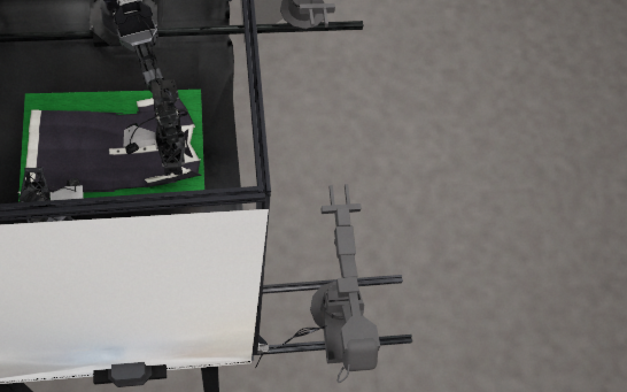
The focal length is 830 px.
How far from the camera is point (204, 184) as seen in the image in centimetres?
241.5

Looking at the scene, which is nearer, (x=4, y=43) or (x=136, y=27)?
(x=136, y=27)

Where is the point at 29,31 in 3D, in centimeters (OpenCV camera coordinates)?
(-87.5, -50.6, 256.8)

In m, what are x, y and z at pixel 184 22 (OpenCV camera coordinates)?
(-0.408, -0.548, 2.635)

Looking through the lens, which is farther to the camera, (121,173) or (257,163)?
(121,173)

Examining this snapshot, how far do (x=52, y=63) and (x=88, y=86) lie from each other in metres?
0.14

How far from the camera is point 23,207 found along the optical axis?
124.2cm

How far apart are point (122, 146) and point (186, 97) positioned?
0.795ft

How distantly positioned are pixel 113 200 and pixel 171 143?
0.86 m

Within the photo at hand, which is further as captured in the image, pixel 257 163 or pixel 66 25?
pixel 66 25

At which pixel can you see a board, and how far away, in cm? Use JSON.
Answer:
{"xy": [59, 102], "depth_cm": 239.8}

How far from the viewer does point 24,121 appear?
2364 mm

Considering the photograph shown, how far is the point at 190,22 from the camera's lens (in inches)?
103.81

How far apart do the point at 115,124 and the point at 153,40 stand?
12.80 inches

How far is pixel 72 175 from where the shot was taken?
7.561ft

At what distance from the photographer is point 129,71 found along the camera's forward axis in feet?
8.34

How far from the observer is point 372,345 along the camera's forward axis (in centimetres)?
192.6

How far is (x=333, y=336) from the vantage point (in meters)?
2.20
